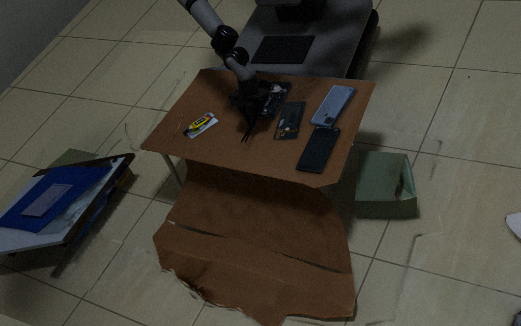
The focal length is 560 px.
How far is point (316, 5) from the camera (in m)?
2.032
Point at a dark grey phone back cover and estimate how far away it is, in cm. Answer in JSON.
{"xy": [294, 119], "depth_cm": 163.9}
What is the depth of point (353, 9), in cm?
203.4
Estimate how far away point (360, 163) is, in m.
1.668
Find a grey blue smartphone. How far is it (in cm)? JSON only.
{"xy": [329, 108], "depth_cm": 161.6}
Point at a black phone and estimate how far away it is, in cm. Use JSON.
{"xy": [320, 138], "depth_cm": 154.8}
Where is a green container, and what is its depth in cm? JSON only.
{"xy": [389, 198], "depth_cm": 155.4}
